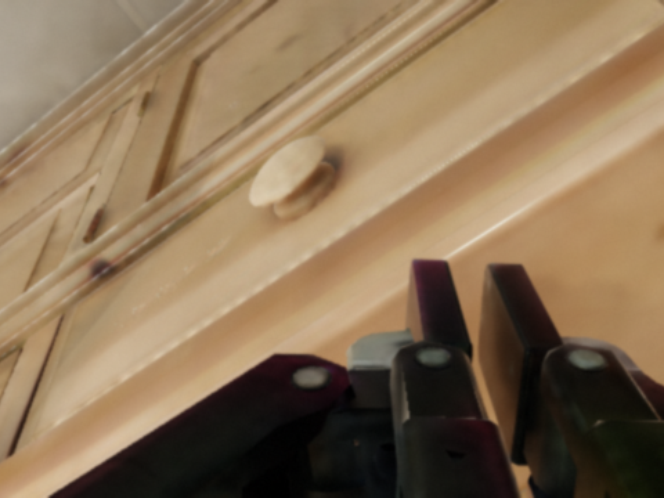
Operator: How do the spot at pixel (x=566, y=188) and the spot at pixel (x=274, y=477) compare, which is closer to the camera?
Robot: The spot at pixel (x=274, y=477)
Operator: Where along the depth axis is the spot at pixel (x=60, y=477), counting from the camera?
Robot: Roughly 10.5 in
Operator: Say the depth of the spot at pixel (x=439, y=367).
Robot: Roughly 4.9 in
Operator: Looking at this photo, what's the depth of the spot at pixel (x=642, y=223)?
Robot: Roughly 8.8 in
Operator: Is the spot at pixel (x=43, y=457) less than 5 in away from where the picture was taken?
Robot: Nope
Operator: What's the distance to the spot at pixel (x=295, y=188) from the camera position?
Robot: Roughly 15.7 in
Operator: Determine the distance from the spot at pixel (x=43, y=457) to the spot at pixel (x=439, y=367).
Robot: Roughly 7.8 in
